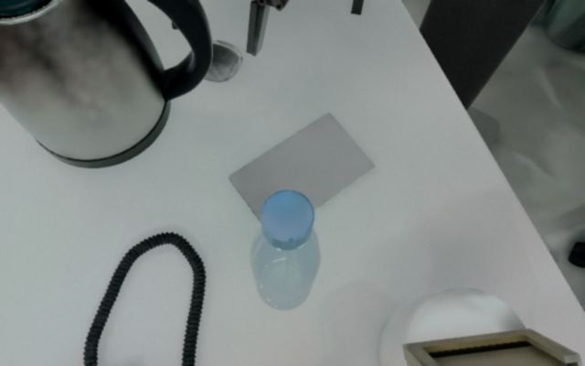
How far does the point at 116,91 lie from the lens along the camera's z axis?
433mm

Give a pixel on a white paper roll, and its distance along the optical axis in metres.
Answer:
(471,306), 0.379 metres

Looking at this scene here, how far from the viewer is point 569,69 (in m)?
1.520

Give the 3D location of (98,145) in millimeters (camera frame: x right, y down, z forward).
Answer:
(-194, -38, 476)

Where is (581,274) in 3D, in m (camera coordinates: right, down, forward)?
(0.778, 0.245, 1.279)

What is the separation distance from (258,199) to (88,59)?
0.214m

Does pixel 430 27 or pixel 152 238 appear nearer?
pixel 152 238

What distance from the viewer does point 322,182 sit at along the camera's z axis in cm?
51.9

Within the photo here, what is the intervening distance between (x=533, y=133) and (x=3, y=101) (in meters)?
1.412

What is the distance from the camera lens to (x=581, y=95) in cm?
148.6

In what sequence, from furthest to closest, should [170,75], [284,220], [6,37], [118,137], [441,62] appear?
[441,62]
[170,75]
[118,137]
[6,37]
[284,220]

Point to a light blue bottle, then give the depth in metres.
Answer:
(293, 268), 0.315 metres

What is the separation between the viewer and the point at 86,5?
1.228ft

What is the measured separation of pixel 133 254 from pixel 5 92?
0.614ft

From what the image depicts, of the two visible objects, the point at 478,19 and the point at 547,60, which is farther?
the point at 547,60

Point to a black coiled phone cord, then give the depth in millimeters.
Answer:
[198,268], 474 millimeters

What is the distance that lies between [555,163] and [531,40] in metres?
0.439

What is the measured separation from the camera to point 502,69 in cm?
151.4

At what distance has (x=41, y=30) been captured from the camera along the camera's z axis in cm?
35.8

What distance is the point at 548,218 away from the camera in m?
1.335
